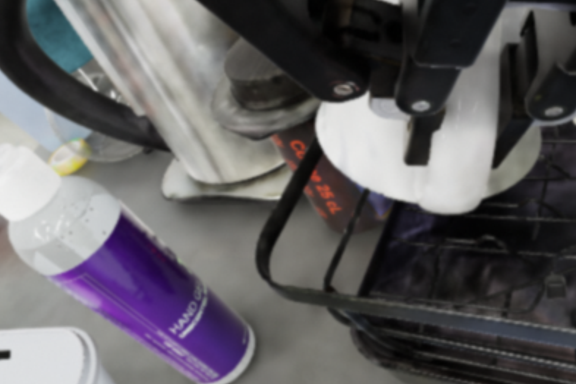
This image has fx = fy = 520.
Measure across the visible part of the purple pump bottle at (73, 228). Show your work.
Physical size ≈ 4.6 cm
Edge pixels: (41, 274), (104, 186)
Apparent size = √((104 − 41)² + (274 − 186)²) = 108 px
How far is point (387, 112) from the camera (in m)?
0.133
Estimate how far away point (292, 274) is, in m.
0.359
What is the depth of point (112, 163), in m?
0.553
